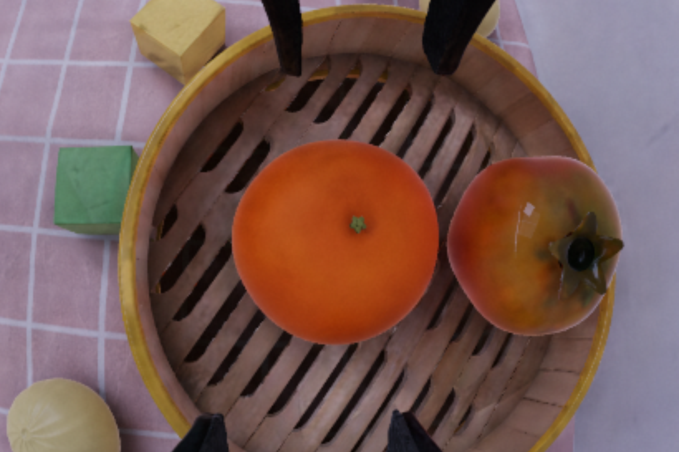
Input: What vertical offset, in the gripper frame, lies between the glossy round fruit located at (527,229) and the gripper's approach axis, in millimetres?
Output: 44 up
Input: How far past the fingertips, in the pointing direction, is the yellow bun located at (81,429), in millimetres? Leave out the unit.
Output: 29
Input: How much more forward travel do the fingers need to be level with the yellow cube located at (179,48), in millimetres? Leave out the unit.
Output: 114
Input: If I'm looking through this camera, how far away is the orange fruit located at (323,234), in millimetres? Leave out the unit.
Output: 131
